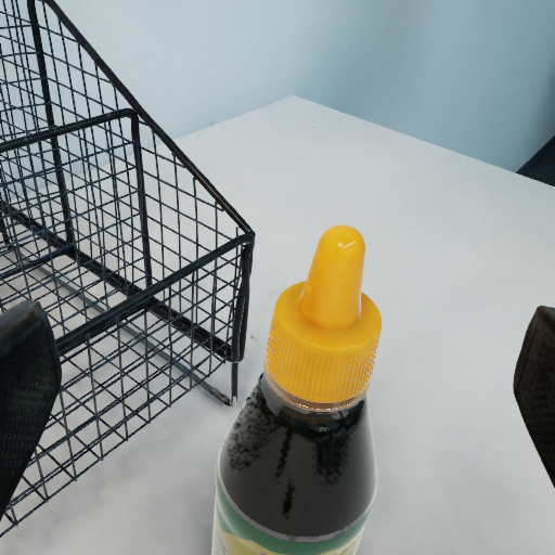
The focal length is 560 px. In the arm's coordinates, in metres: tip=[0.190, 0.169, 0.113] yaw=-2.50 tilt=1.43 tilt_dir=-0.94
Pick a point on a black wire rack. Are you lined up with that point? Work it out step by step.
Black wire rack: pixel (103, 319)
Spot straight below the gripper: below the picture
Offset right in the picture ~ -0.057 m
Offset up in the picture ~ 0.052 m
Picture right, in the arm's axes = (cos(yaw), sin(yaw)) = (cos(-2.50), sin(-2.50)) = (-0.801, -0.598)
Picture up, in the arm's axes = (-sin(yaw), cos(yaw)) = (0.598, -0.801)
Move = offset right * picture right + offset up * picture up = -0.057 * (-0.801, -0.598) + 0.052 * (0.598, -0.801) = (0.077, -0.008) m
Goal = tip + move = (0.190, 0.169) + (0.077, -0.008) = (0.267, 0.161) m
Distance to move = sqrt(0.077**2 + (-0.008)**2) = 0.077 m
Lined up (within 0.02 m)? 0.077 >= 0.02, so no
